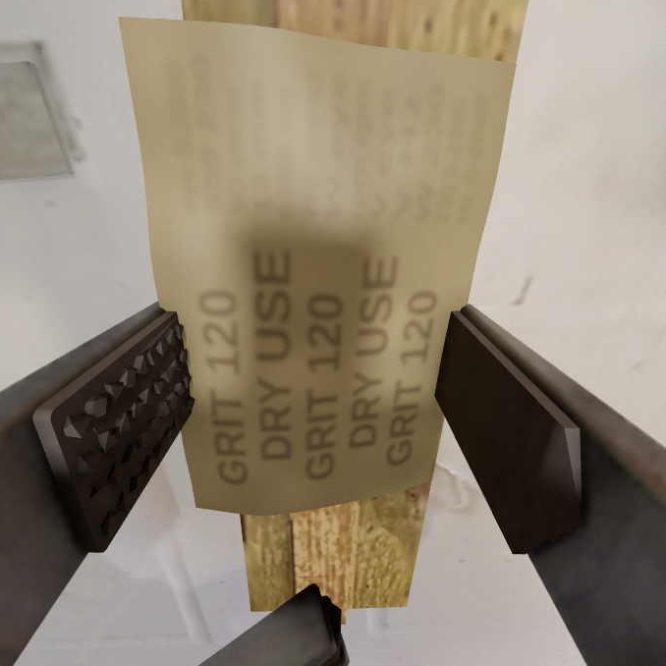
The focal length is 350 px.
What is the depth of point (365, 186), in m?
0.067
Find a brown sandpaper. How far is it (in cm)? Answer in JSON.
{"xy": [386, 192], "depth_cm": 6.8}
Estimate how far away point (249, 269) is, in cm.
7.2
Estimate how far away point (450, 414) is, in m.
0.082
